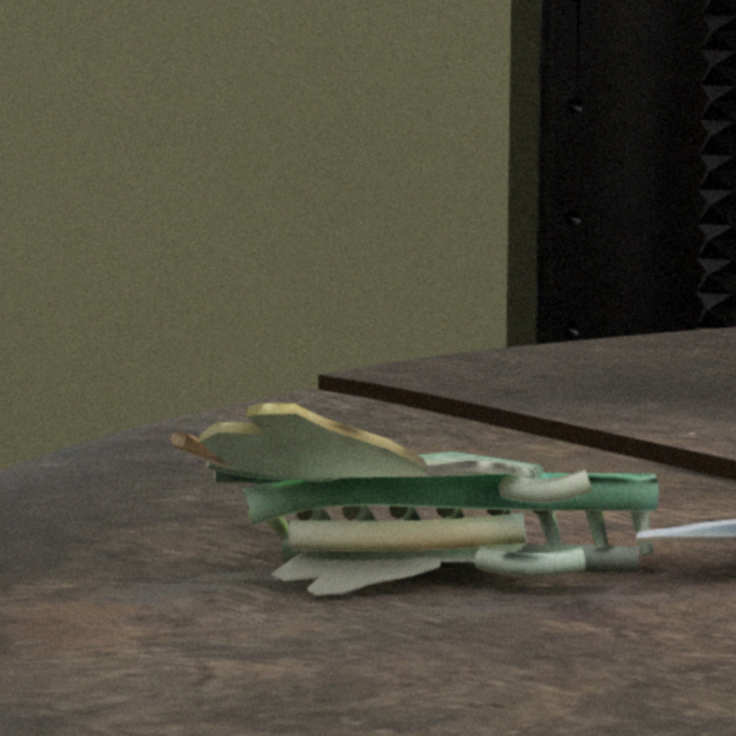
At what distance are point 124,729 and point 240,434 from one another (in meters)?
0.11

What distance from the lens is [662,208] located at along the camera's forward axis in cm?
166.8

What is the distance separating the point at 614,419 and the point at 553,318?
0.55 m

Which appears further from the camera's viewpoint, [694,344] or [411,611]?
[694,344]

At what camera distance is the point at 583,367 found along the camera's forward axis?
3.835 feet

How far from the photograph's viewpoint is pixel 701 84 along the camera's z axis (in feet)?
5.37

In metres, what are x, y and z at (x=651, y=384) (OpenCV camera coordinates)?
(0.071, 0.004, 1.137)

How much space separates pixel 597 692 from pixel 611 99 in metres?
0.87

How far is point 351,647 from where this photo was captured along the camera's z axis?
0.84 m

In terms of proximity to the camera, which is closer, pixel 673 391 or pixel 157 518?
pixel 157 518

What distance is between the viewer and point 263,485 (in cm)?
90.7

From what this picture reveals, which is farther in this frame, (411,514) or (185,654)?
(411,514)

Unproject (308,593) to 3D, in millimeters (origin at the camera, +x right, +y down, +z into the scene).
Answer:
(-12, 44, 888)

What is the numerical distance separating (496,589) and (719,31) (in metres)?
0.77

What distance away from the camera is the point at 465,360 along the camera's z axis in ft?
3.88

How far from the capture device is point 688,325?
1.68 m

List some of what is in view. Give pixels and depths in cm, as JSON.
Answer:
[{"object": "butterfly hair clip", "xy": [351, 476], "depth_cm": 89.0}]

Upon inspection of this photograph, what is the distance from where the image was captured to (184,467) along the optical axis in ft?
3.39
